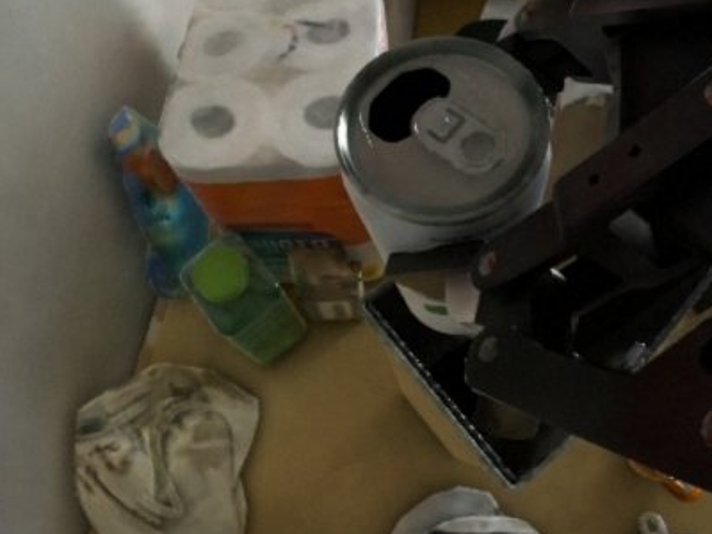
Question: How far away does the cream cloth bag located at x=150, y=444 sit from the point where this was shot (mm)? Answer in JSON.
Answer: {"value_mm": 550}

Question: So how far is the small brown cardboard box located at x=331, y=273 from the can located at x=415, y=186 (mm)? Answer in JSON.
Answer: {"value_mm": 454}

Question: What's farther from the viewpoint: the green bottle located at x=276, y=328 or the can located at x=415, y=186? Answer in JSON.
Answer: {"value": "green bottle"}

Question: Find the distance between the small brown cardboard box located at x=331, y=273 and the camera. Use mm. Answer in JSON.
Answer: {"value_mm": 574}

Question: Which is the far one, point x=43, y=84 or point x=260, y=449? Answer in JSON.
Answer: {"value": "point x=260, y=449"}

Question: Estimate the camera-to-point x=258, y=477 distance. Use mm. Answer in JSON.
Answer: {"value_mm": 615}

